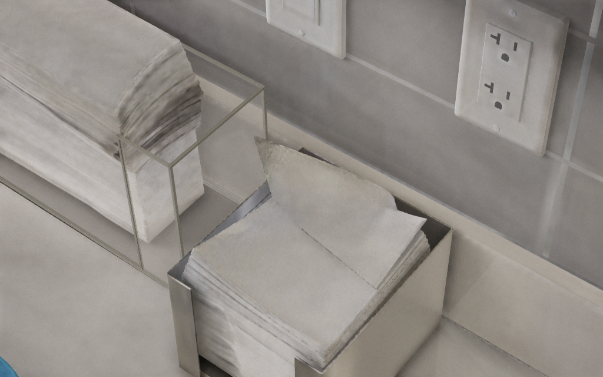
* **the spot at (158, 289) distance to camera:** 0.97 m
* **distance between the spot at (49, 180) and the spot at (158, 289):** 0.16 m
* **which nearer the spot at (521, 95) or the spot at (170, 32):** The spot at (521, 95)
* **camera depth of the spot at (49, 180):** 1.05 m
